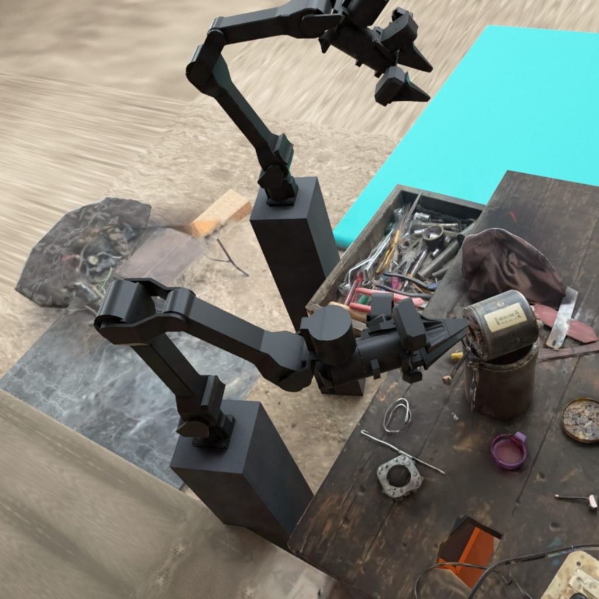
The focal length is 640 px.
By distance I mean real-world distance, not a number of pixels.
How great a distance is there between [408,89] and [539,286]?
42.6 centimetres

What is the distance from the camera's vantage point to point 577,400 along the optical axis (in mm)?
1021

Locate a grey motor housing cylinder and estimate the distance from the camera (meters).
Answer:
(495, 314), 0.892 meters

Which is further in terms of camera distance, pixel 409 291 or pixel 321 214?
pixel 321 214

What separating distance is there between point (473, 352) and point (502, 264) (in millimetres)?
195

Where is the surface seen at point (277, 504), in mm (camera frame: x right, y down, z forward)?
(-44, 410, 1270)

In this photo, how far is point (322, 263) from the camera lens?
157.5 centimetres

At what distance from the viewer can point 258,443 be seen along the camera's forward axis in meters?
1.165

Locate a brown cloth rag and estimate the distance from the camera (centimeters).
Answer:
[497, 250], 115.8 centimeters

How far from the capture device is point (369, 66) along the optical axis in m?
1.161

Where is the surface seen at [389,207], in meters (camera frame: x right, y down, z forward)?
(0.208, -0.212, 1.473)

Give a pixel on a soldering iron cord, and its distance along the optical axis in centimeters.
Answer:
(477,584), 84.8 centimeters

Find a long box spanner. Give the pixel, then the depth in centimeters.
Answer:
[433,265], 138.2 centimeters

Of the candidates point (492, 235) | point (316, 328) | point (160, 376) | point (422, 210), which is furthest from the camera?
point (422, 210)

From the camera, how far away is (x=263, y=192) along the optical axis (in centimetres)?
153.7

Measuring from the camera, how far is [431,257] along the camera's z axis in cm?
142.1

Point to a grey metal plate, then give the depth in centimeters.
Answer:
(382, 470), 102.1 centimeters

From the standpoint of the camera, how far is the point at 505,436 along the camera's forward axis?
100.8cm

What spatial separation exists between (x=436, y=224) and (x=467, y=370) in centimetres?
54.9

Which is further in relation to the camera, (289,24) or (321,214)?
(321,214)

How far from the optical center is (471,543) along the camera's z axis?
139.4 centimetres

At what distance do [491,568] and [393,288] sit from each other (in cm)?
63.6
